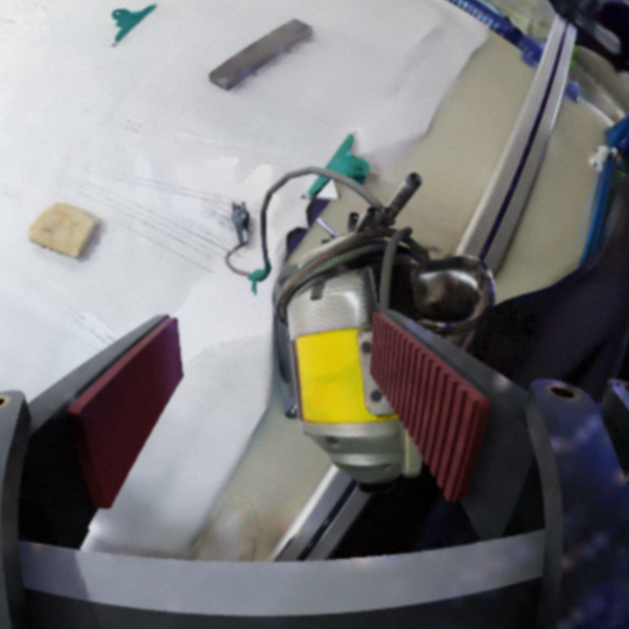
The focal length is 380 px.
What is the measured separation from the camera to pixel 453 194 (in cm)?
59.6

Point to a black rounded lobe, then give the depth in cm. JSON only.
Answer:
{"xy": [440, 287], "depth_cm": 20.2}

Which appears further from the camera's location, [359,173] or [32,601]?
[359,173]

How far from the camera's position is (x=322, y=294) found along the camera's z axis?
241mm

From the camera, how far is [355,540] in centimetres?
49.0

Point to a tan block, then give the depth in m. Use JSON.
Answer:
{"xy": [65, 229], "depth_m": 0.498}

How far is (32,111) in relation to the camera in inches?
21.54

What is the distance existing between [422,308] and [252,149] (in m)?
0.47

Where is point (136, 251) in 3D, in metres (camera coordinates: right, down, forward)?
(-0.263, -0.105, 0.522)

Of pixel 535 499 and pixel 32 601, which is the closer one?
pixel 32 601

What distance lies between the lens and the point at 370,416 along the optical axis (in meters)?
0.22

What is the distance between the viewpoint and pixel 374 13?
0.66m

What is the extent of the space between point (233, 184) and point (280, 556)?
571mm

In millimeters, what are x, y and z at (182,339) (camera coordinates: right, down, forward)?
(-186, 32, 508)

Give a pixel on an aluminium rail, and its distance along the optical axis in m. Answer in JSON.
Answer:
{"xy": [500, 230], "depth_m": 0.589}

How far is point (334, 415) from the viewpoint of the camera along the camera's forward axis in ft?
0.76

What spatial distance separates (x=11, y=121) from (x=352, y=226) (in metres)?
0.78

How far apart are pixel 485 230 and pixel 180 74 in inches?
23.68

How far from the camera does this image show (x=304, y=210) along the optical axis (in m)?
0.56

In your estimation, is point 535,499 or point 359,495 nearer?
point 535,499
